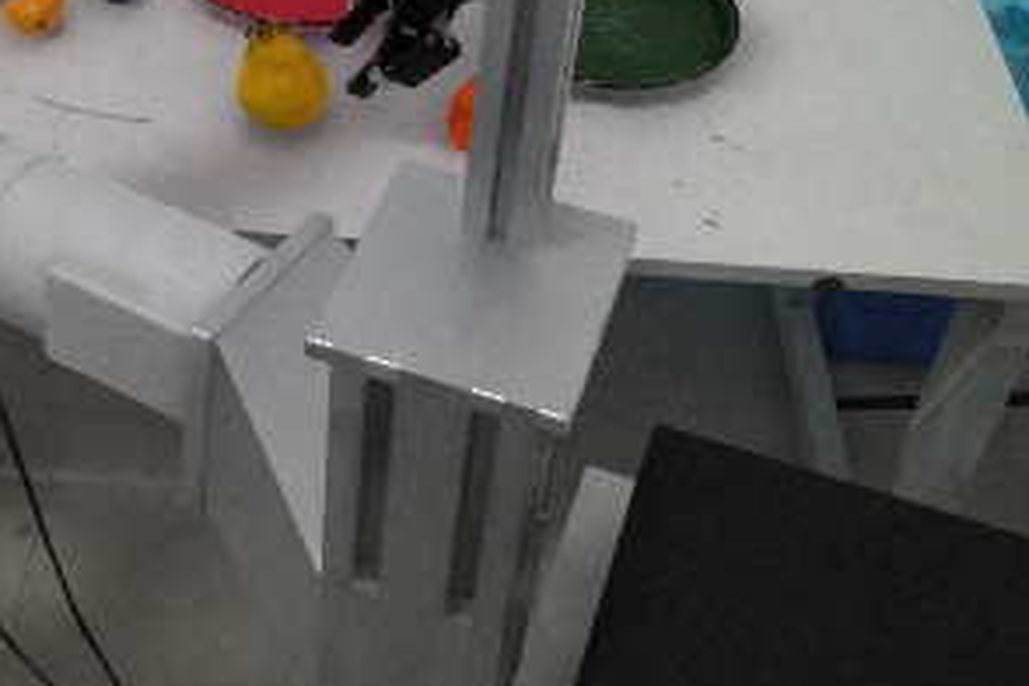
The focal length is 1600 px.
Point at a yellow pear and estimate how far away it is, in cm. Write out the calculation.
Pixel: (278, 82)
Opposite edges: (248, 44), (311, 122)
Size in the image = sqrt((311 - 248)^2 + (122 - 44)^2) = 100 px
Real size: about 8.1 cm
Distance from the camera = focal length * real size / size in the image = 1600 * 8.1 / 100 = 129.6 cm
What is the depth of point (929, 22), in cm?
147.8
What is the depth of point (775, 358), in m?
1.937
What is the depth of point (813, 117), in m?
1.365
